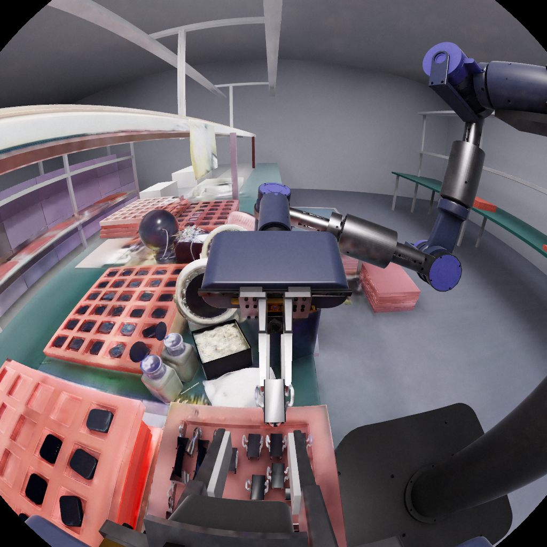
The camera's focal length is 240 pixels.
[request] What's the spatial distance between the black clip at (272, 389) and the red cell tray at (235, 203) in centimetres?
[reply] 121.1 cm
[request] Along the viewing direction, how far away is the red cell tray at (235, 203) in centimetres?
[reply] 126.2 cm
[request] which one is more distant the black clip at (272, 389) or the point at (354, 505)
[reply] the point at (354, 505)
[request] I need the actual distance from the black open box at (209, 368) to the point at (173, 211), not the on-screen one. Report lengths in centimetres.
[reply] 101.7 cm
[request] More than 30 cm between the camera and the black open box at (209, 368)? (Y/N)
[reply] Y
